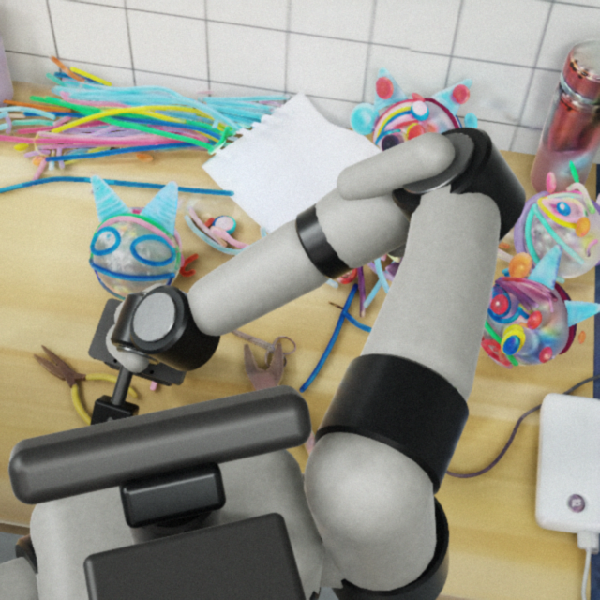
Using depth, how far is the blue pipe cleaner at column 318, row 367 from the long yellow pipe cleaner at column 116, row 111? 1.4ft
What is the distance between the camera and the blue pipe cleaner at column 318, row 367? 4.1ft
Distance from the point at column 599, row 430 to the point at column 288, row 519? 1.7ft
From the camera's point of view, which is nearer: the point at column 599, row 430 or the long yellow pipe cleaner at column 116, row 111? the point at column 599, row 430
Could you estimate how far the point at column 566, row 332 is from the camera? 3.9ft
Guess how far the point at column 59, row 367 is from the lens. 4.0ft
